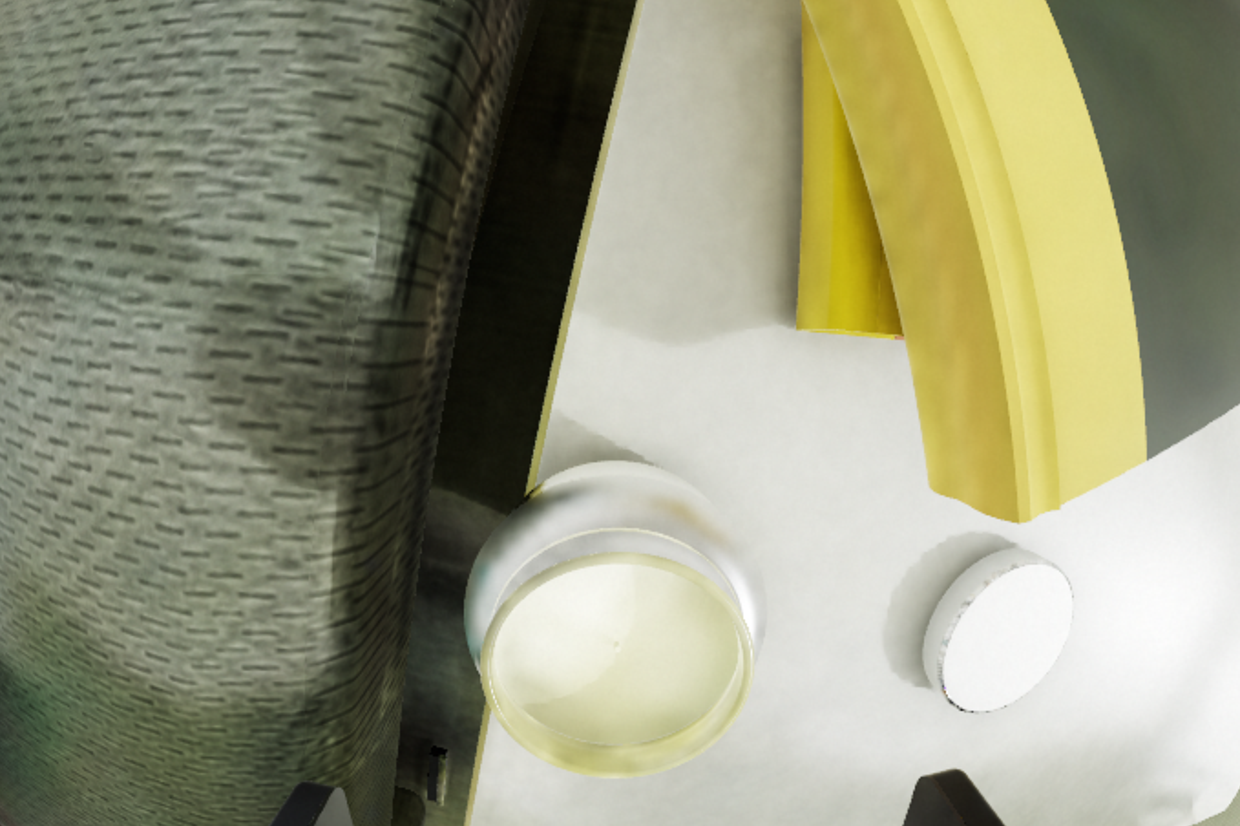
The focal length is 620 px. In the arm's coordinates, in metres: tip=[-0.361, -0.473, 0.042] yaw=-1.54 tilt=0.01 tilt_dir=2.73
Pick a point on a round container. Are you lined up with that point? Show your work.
Round container: pixel (669, 635)
Going straight down, the gripper lands at: (623, 647)
Error right in the image ≈ 0.011 m
Error up in the image ≈ 0.004 m
Image right, in the arm's axes = (cos(yaw), sin(yaw)) = (cos(-1.54), sin(-1.54)) = (0.031, -1.000)
Image up, in the arm's axes = (-sin(yaw), cos(yaw)) = (1.000, 0.031)
Move = error right · image right + error up · image up = 0.011 · (0.031, -1.000) + 0.004 · (1.000, 0.031) = (0.004, -0.011) m
Goal = tip + move = (-0.361, -0.473) + (0.004, -0.011) = (-0.357, -0.484) m
Distance to move = √(0.004² + (-0.011)²) = 0.012 m
Lined up (within 0.02 m)? 0.012 < 0.02, so yes
